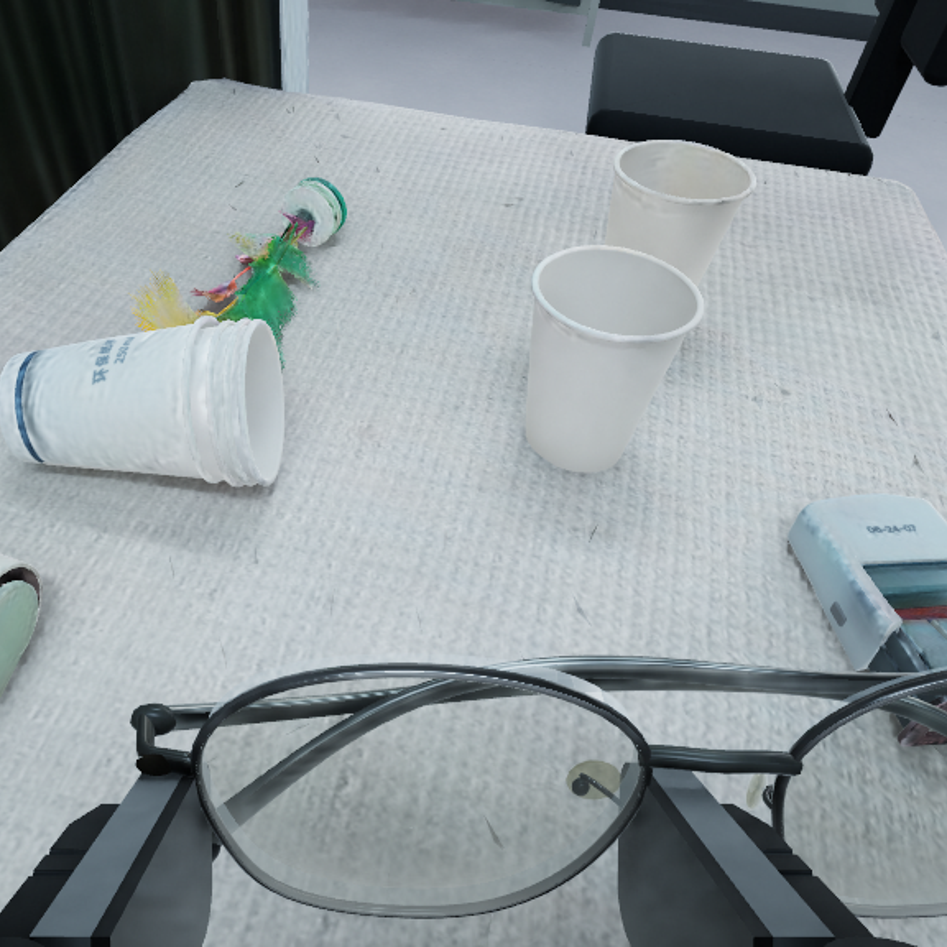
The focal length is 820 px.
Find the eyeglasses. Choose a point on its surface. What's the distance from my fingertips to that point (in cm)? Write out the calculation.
Where the fingertips would meet: pixel (415, 849), depth ≈ 10.1 cm
Eyeglasses: pixel (533, 752), depth ≈ 9.0 cm
Forward = object depth - fingertip depth = 9.0 - 10.1 = -1.1 cm
Right of the fingertips ≈ 1.2 cm
Down from the fingertips ≈ -1.6 cm
Total distance = √(forward² + right² + down²) = √((-1.1)² + 1.2² + (-1.6)²) = 2.3 cm
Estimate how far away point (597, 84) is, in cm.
139.6
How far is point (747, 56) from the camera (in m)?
1.505
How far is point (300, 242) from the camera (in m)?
0.539
